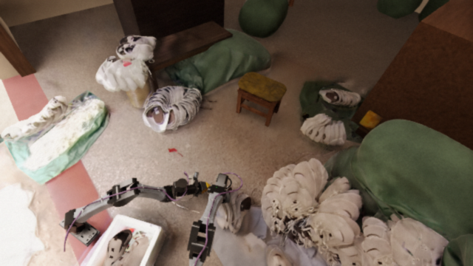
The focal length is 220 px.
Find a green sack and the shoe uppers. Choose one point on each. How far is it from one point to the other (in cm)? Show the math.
Green sack: pixel (82, 148), depth ≈ 155.3 cm
Shoe uppers: pixel (134, 46), depth ≈ 153.0 cm
Difference in the image plane ≈ 79.0 cm
Depth difference = 155.3 − 153.0 = 2.3 cm
Distance = √(difference in the image plane² + depth difference²) = √(79.0² + 2.3²) = 79.0 cm
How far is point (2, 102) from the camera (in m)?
1.791
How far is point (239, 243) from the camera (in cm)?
125.8
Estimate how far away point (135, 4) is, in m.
1.860
